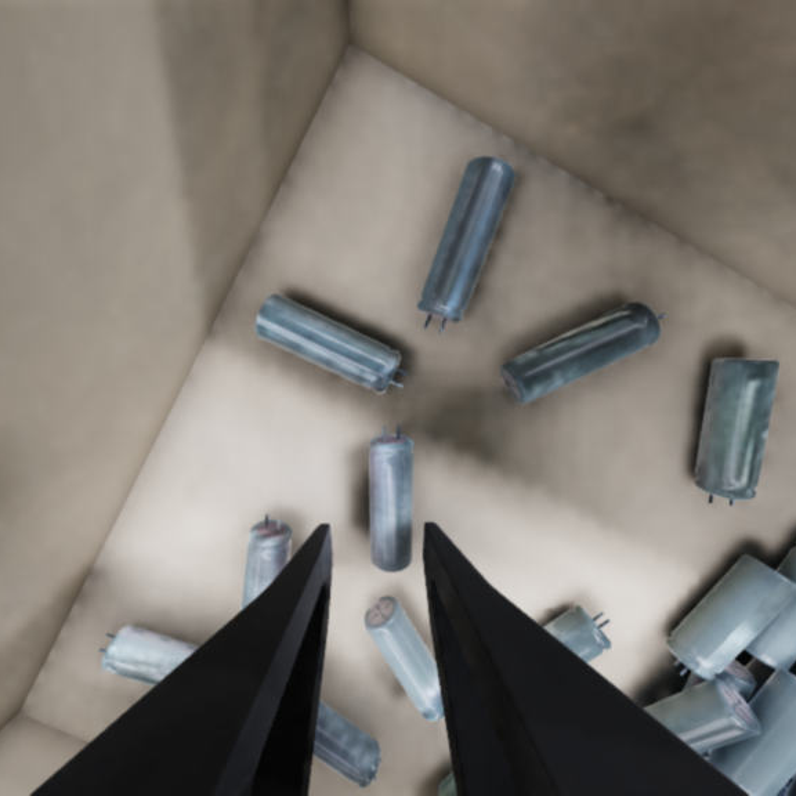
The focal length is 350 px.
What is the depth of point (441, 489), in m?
0.12
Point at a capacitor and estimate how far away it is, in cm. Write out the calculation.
Position in the image: (397, 512)
Opposite edges: (391, 433), (391, 571)
Apparent size = 571 − 433 = 138 px
Physical size ≈ 4.2 cm
Distance from the camera = focal length × physical size ÷ apparent size = 350 × 4.2 ÷ 138 = 10.7 cm
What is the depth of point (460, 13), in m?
0.07
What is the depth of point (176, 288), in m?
0.08
